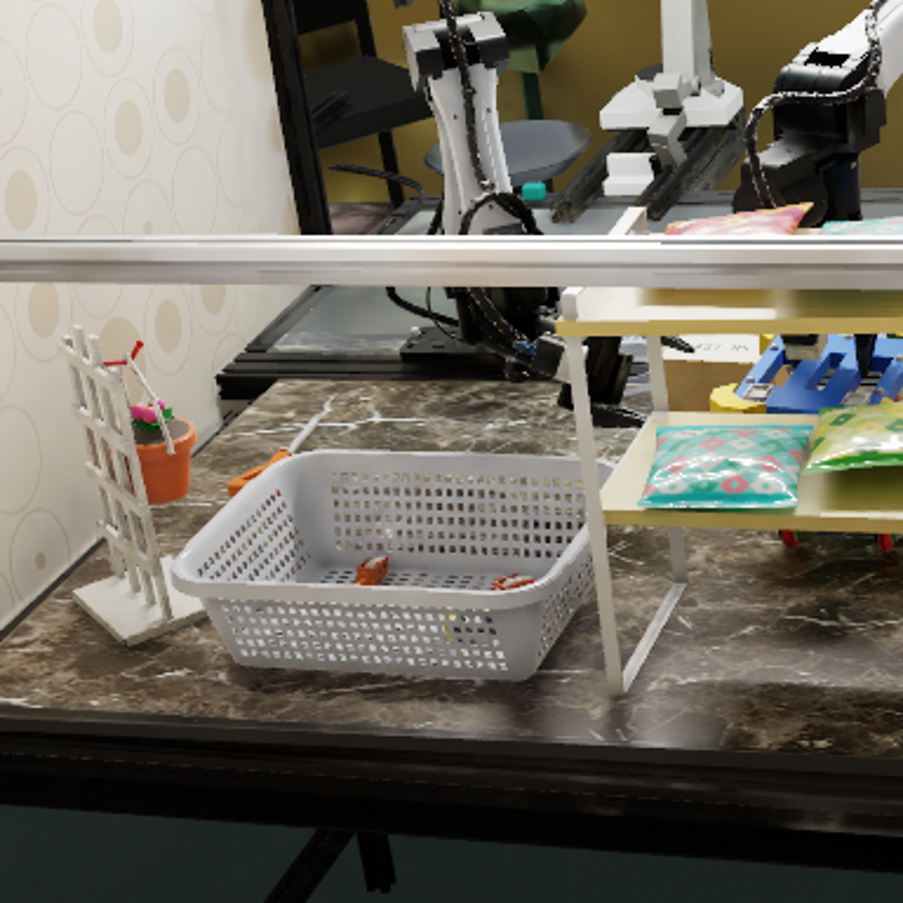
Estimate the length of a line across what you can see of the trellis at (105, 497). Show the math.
Real size ≈ 27.9 cm
Endpoints: (56, 343), (150, 638)
Size in the image = √((150 - 56)² + (638 - 343)²) = 310 px
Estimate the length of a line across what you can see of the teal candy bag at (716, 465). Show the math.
Real size ≈ 12.0 cm
Endpoints: (651, 465), (801, 465)
Size in the image = 801 - 651 = 150 px
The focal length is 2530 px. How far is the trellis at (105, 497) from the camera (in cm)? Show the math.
Distance from the camera = focal length · real size / size in the image = 2530 · 27.9 / 310 = 227.7 cm
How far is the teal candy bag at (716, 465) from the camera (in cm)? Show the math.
Distance from the camera = focal length · real size / size in the image = 2530 · 12.0 / 150 = 202.4 cm
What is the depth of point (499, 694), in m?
2.100
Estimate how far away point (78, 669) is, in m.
2.239
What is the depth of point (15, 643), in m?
2.299
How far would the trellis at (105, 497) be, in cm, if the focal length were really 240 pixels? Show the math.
Distance from the camera = focal length · real size / size in the image = 240 · 27.9 / 310 = 21.6 cm
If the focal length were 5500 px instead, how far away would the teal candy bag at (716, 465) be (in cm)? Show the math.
Distance from the camera = focal length · real size / size in the image = 5500 · 12.0 / 150 = 440.0 cm
